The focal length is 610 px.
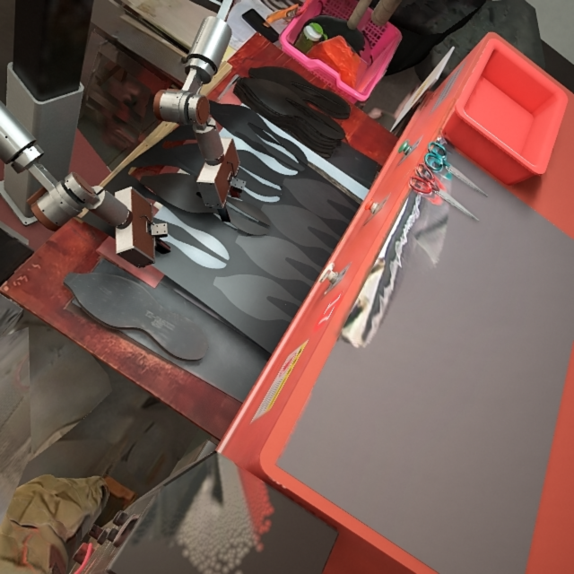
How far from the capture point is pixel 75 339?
131.3 centimetres

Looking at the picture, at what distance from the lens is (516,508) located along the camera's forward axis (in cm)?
110.3

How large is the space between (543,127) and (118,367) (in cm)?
119.5

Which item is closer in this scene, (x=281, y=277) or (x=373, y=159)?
(x=281, y=277)

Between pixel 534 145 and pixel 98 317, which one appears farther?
pixel 534 145

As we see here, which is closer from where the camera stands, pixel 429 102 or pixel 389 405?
pixel 389 405

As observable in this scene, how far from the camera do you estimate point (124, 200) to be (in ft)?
4.296

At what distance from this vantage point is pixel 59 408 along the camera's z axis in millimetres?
1598

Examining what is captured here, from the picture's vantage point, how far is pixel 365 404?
3.509ft

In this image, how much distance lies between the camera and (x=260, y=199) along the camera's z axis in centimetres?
162.8

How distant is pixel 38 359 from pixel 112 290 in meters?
0.394

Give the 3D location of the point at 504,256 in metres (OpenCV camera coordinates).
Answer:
(0.493, -0.070, 1.384)

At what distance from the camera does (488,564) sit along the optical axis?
103.2 cm

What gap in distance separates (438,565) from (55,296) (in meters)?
0.932

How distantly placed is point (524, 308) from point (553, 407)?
221 millimetres

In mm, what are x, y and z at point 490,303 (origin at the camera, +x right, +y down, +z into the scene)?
(432, 35, 1301)

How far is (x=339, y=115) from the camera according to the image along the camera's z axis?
76.69 inches
